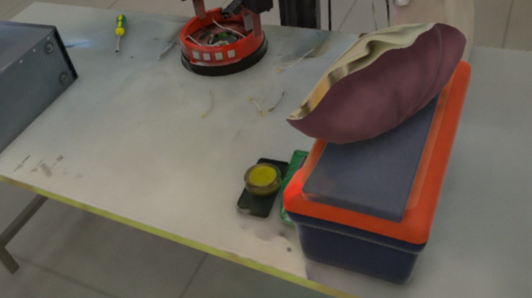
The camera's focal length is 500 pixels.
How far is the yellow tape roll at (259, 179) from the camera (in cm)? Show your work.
Physical size ≈ 7.0 cm
Edges: (244, 182), (281, 176)
Apparent size = √((281 − 244)² + (182 − 176)²) = 37 px
Distance = focal length × physical size ÷ apparent size = 500 × 7.0 ÷ 37 = 94.6 cm
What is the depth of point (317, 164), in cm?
73.5
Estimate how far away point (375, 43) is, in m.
0.745
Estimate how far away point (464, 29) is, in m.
1.052
